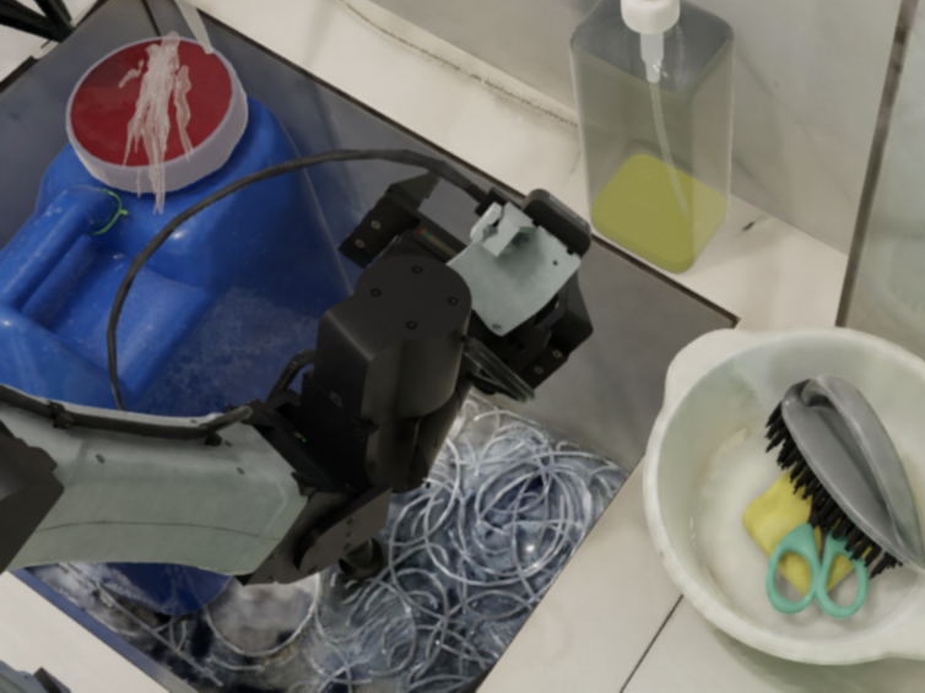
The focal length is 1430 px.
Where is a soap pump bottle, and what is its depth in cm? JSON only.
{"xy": [632, 108], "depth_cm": 86.0}
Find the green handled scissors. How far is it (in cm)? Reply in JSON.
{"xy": [831, 547], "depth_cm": 86.6}
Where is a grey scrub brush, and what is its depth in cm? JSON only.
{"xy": [839, 454], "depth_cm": 86.1}
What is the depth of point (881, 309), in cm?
88.3
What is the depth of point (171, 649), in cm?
125.4
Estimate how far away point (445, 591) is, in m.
1.252
